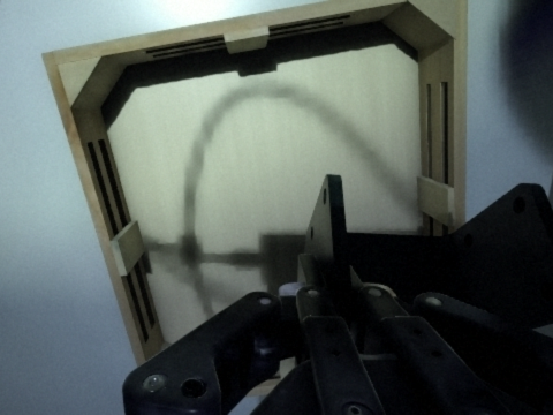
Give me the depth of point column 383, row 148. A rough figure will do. 0.30 m
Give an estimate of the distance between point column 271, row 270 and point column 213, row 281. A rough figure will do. 0.06 m
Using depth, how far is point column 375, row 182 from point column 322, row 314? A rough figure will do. 0.22 m
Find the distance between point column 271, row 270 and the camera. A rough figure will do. 0.33 m
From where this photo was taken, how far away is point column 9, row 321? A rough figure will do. 0.32 m
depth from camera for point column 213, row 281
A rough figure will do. 0.33 m
